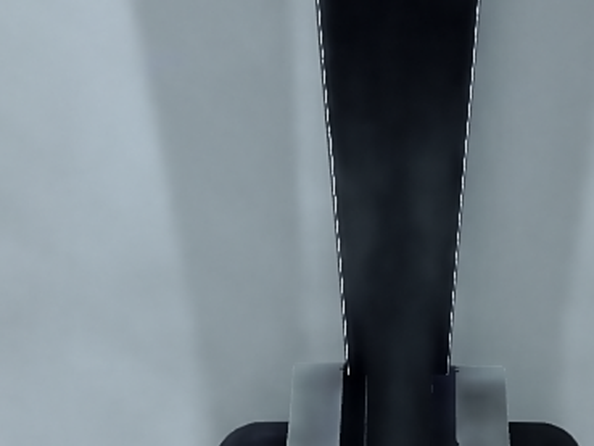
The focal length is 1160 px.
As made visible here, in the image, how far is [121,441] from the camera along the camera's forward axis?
144 millimetres

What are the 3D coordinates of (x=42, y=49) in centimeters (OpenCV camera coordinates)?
(-2.3, -1.6, 10.7)

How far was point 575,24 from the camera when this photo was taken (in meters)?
0.101

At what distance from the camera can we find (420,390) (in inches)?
4.23

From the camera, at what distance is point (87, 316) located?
13.0 centimetres

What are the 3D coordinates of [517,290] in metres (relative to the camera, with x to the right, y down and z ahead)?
(0.024, 0.007, 0.123)

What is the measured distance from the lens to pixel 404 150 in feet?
0.293

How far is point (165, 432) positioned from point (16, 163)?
42 mm

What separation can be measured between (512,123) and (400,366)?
0.025 m

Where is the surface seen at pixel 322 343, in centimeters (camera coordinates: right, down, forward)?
(0.3, 1.3, 13.0)

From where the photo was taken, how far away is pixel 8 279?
4.99 inches

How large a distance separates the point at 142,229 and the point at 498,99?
39 millimetres

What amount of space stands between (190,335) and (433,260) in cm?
4.2

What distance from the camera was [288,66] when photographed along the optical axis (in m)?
0.106

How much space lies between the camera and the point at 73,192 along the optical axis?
11.8 centimetres

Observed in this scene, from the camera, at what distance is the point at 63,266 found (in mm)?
125
